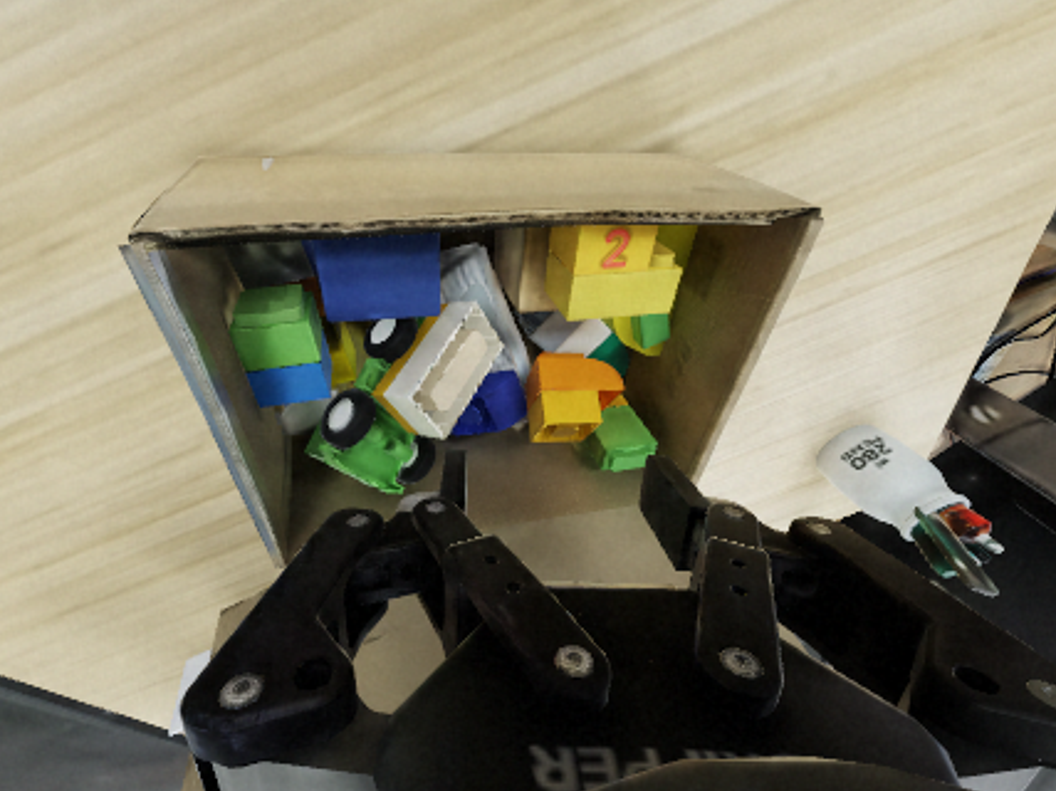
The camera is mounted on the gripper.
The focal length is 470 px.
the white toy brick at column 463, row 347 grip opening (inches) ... 1.5
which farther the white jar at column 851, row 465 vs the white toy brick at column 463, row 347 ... white jar
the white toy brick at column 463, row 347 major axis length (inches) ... 2.7
